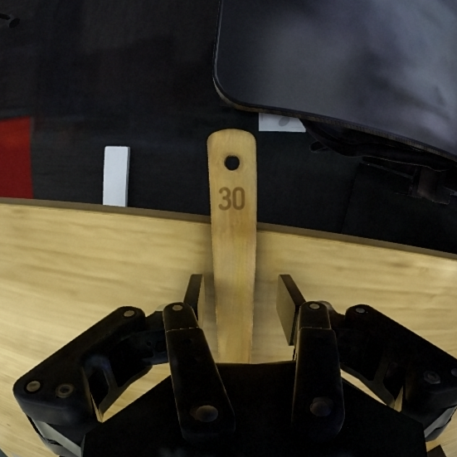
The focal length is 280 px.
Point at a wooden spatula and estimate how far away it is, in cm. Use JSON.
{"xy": [235, 228], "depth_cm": 13.8}
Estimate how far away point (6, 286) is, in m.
0.164
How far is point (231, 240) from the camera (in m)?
0.139
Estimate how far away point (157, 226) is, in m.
0.147
